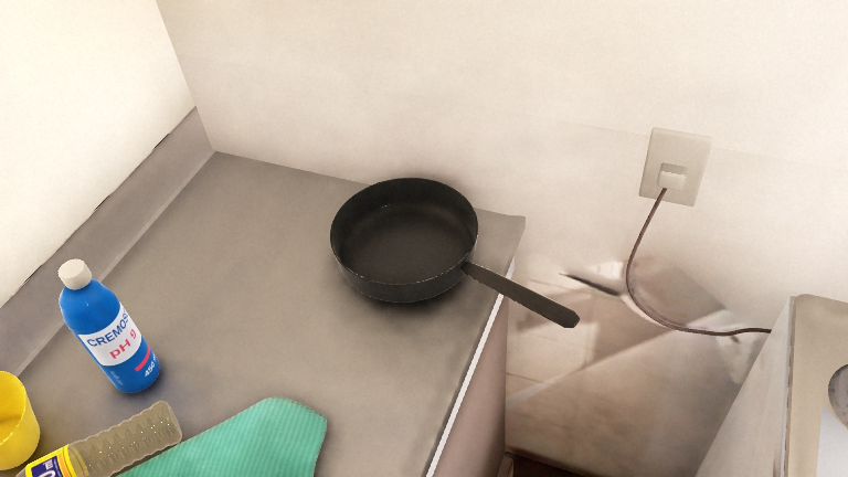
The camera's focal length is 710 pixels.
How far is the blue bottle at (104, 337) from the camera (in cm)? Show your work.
Actual size ≈ 6.2 cm
Edges: (87, 351), (130, 318)
Apparent size = √((130 − 87)² + (351 − 318)²) = 54 px
Depth = focal length × actual size / apparent size = 710 × 6.2 / 54 = 81.5 cm
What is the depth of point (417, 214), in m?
1.118
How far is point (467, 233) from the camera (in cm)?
107.2
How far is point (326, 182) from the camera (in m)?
1.189
